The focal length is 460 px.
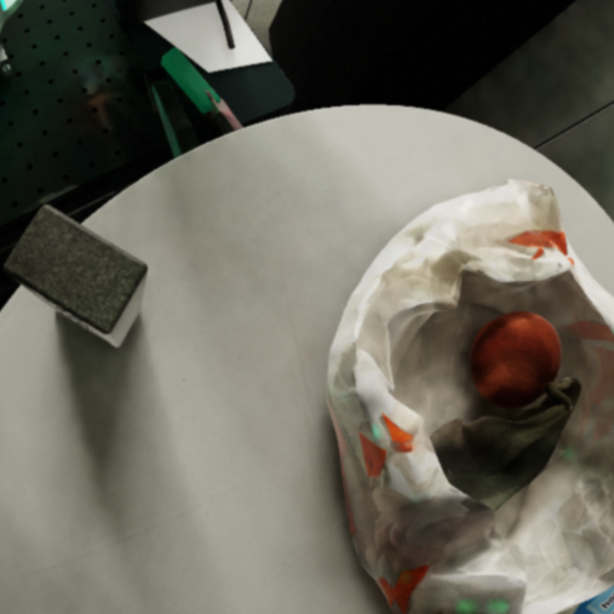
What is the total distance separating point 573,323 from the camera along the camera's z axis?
0.368 meters

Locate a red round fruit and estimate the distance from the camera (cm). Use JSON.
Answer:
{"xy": [501, 348], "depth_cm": 31.2}

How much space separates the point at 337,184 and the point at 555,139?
84.0cm

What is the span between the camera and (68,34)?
350 millimetres

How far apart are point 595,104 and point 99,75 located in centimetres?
94.8

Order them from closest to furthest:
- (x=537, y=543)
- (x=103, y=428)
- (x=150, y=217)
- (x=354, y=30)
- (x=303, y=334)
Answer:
(x=103, y=428), (x=150, y=217), (x=303, y=334), (x=537, y=543), (x=354, y=30)

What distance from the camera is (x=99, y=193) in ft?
1.212

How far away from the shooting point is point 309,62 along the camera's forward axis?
127.1cm

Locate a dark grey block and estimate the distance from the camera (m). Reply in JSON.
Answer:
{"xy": [70, 274], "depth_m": 0.153}

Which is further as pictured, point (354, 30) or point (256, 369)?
point (354, 30)

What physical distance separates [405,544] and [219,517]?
12.4cm

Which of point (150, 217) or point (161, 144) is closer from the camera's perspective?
point (150, 217)

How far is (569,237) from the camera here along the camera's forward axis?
0.450m

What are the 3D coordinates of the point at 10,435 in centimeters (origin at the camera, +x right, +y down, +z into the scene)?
(-18.2, 8.6, 23.7)

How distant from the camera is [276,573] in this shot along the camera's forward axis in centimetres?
28.9

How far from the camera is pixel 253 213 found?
0.317 m

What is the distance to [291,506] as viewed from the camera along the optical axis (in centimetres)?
29.9

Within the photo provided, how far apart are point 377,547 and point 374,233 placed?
23.2 centimetres

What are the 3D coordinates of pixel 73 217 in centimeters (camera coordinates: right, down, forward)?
(-61.2, -22.8, 107.3)
